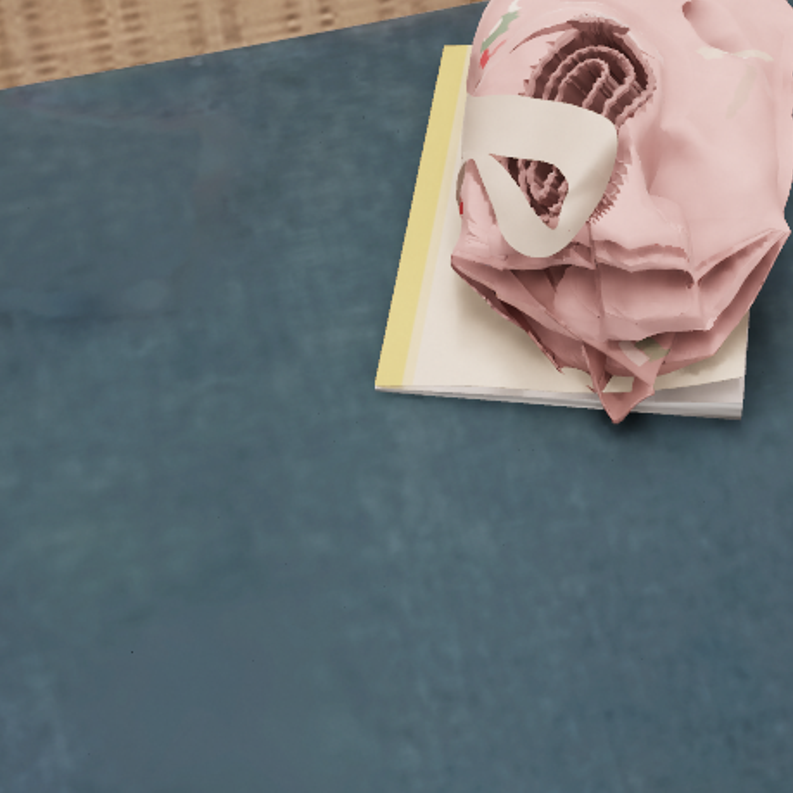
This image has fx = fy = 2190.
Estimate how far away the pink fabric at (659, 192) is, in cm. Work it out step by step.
True span ≈ 13.0 cm
Opposite edges: (456, 181), (787, 199)
Span in pixels = sqrt((787 - 456)^2 + (199 - 181)^2) = 331 px
Depth = focal length * true span / span in pixels = 2190 * 13.0 / 331 = 86.0 cm
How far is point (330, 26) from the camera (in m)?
1.438
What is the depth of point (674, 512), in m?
0.832
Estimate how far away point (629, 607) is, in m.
0.805
